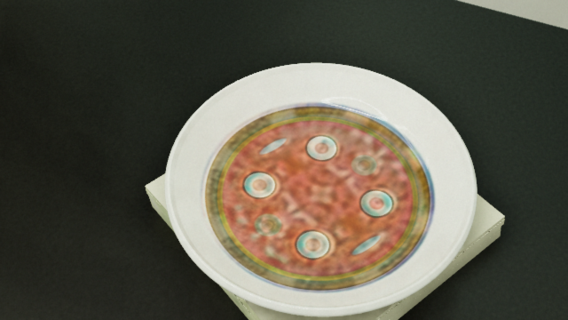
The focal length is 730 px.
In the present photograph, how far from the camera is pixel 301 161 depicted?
0.727 ft

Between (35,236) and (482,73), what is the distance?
0.16m

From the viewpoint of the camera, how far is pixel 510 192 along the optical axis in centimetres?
23.4

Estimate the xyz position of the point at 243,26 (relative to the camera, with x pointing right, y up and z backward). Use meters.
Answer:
(-0.016, 0.052, -0.283)

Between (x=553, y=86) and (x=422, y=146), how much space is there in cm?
7.2

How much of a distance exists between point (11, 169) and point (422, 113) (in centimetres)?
13.4

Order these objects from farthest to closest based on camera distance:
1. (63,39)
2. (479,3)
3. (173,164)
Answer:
(479,3) → (63,39) → (173,164)

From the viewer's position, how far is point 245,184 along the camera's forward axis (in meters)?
0.22

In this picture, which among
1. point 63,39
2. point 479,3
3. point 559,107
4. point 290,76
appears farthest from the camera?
point 479,3

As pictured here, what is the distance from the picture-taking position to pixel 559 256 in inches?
8.63

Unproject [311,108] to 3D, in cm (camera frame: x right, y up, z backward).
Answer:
(0.9, 1.6, -23.2)

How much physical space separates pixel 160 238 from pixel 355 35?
4.39 inches

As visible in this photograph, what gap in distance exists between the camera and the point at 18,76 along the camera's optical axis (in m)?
0.27

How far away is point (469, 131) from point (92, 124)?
129mm

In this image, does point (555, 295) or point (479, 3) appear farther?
point (479, 3)

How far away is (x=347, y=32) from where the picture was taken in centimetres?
28.0

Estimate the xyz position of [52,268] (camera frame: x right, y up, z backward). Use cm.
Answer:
(-6.9, -3.2, -21.8)

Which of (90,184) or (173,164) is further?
(90,184)

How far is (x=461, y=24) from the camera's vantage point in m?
0.28

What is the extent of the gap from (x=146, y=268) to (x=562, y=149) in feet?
0.46

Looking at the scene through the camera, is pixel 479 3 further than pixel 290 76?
Yes

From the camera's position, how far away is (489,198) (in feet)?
0.76

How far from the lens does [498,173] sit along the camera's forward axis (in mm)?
238
